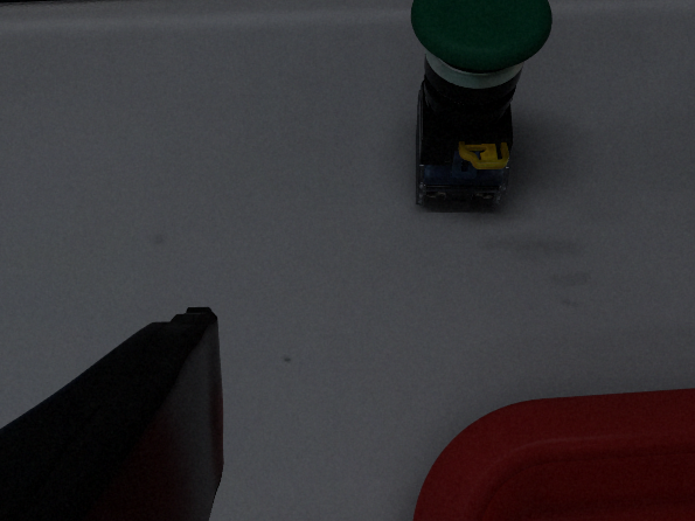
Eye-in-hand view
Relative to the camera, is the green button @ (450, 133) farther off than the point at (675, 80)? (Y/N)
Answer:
N
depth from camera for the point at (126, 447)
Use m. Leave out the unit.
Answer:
0.067
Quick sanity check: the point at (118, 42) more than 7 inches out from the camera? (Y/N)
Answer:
Y
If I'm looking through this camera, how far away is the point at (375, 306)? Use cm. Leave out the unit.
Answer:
25.3
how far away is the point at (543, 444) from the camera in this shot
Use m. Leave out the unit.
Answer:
0.198
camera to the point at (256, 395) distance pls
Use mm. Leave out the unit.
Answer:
240
